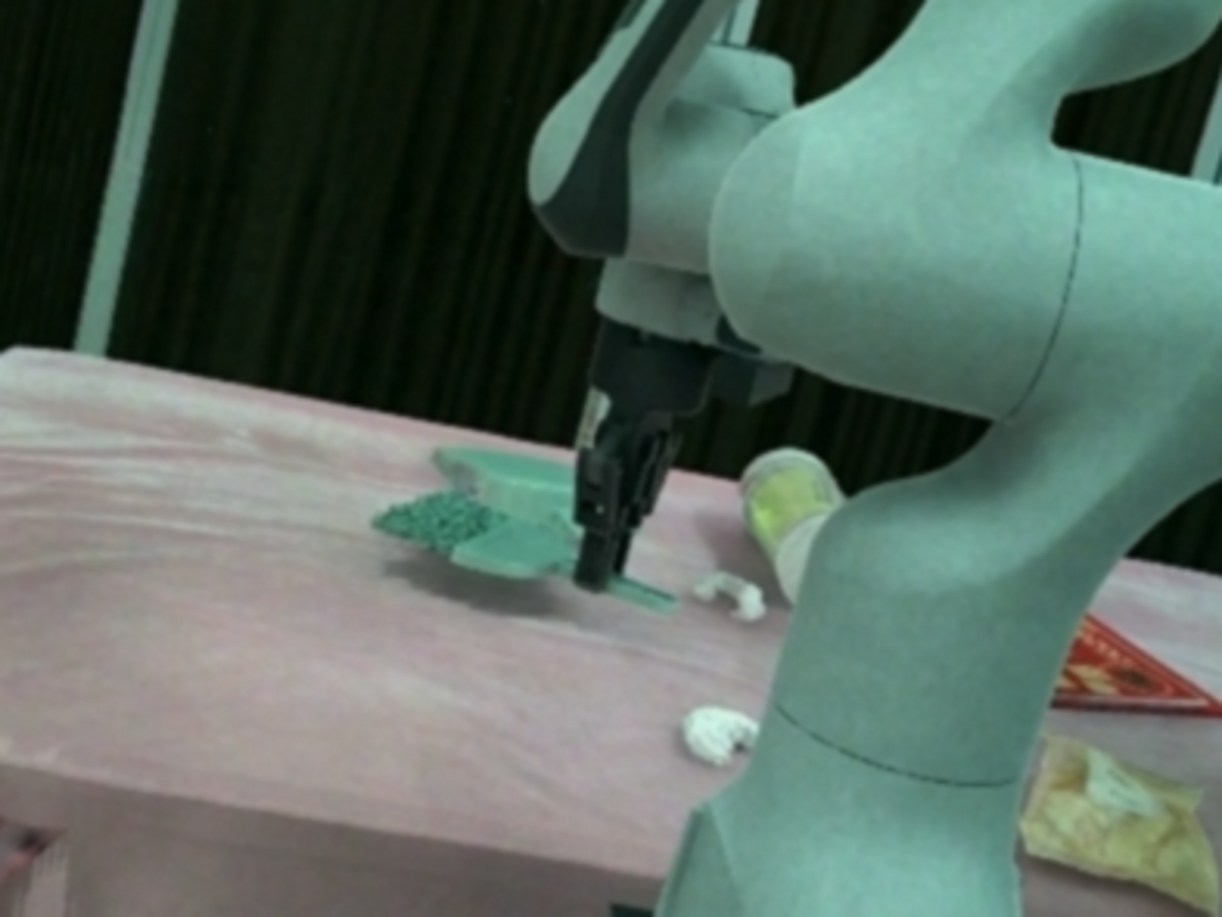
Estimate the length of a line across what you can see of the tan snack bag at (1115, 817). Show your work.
Physical size ≈ 10.1 cm
Edges: (1032, 790), (1212, 850)
Apparent size = √((1212 − 1032)² + (850 − 790)²) = 190 px
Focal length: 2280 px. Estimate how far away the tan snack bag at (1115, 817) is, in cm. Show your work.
Distance = focal length × physical size ÷ apparent size = 2280 × 10.1 ÷ 190 = 121.2 cm
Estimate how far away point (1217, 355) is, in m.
0.860
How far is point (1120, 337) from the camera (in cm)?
85.9
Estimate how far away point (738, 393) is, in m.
1.364
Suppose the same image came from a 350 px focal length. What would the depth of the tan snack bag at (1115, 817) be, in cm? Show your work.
Distance = focal length × physical size ÷ apparent size = 350 × 10.1 ÷ 190 = 18.6 cm
